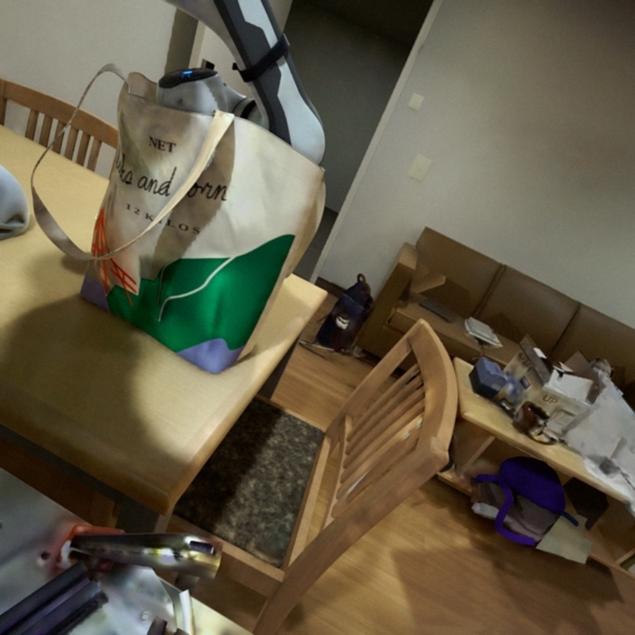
<question>Please tell me whether the wooden chair seen at (x=251, y=493) or the cloth tote bag seen at (x=200, y=177) is farther from the camera.</question>
<answer>wooden chair</answer>
<question>From pixel (x=487, y=413), how far is pixel (x=106, y=151)? (in inches)</question>
<answer>84.3</answer>
<question>Looking from the camera, how much further away is pixel (x=383, y=306) than pixel (x=487, y=413)? (in inches)</question>
<answer>28.6</answer>
